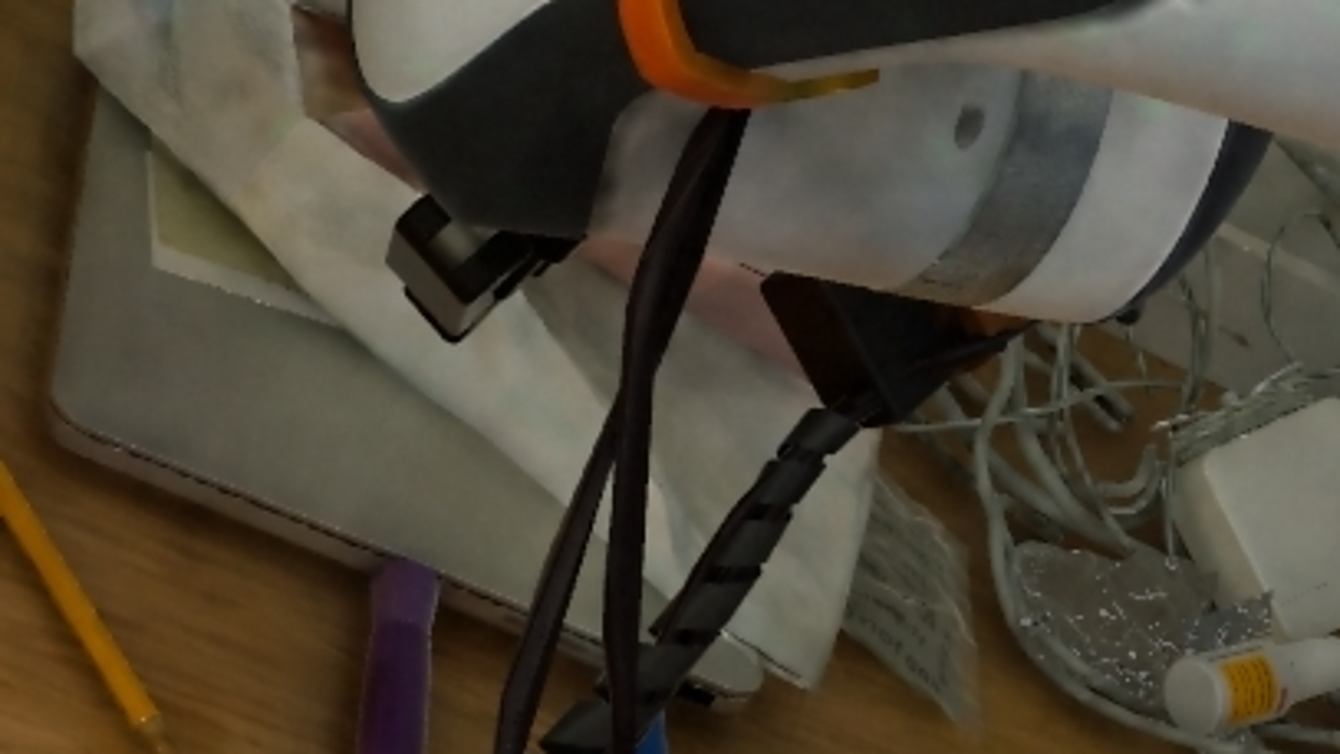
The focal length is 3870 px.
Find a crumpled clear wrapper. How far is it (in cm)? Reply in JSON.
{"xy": [1074, 587], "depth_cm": 122.2}
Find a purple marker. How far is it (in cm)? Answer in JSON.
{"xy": [400, 686], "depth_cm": 100.0}
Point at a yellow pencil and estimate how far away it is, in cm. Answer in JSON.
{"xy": [27, 525], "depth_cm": 98.5}
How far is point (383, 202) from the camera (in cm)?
110.1
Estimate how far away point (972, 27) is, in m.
0.601
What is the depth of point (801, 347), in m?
0.868
